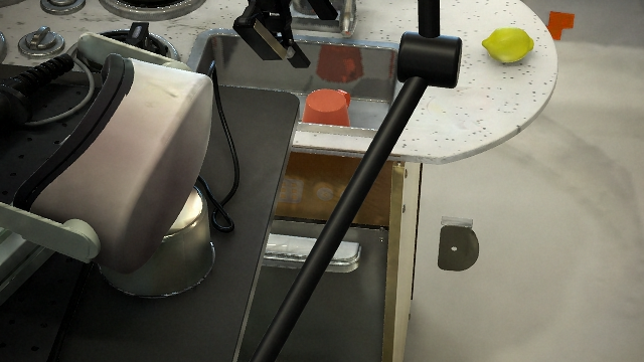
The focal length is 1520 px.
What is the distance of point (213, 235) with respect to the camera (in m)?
1.27

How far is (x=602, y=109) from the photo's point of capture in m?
2.63

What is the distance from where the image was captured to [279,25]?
160.7cm

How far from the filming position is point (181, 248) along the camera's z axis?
3.906 ft

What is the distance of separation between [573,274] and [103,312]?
4.034ft

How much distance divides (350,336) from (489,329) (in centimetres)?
47.5

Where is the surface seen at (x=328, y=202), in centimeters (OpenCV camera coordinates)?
(0.7, 2.4, 165.2)

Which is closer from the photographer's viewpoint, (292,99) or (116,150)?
(116,150)

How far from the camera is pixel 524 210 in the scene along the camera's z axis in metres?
2.41

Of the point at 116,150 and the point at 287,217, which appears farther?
the point at 287,217

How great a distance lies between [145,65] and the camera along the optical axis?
118.5 centimetres

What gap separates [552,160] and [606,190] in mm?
110

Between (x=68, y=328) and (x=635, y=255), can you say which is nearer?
(x=68, y=328)

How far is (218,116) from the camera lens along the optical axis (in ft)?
4.60

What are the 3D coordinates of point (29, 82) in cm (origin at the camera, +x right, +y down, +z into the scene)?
(-26.5, -8.9, 137.5)

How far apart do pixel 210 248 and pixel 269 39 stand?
402 mm

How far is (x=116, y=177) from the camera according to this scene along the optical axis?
1.10m
